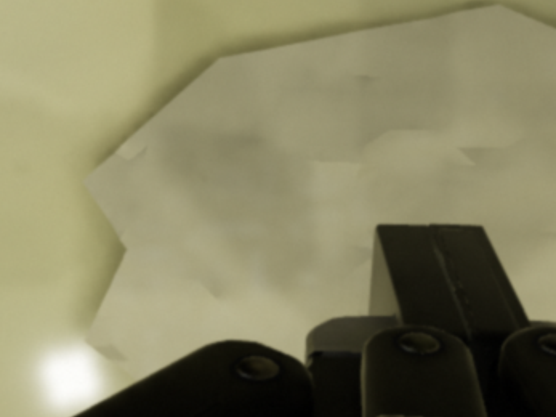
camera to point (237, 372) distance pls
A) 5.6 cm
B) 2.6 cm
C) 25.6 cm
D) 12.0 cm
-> D
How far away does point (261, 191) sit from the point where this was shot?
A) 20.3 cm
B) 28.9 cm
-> A
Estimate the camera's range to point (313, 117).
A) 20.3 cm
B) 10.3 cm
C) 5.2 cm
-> A
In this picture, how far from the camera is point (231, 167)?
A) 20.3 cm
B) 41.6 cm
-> A
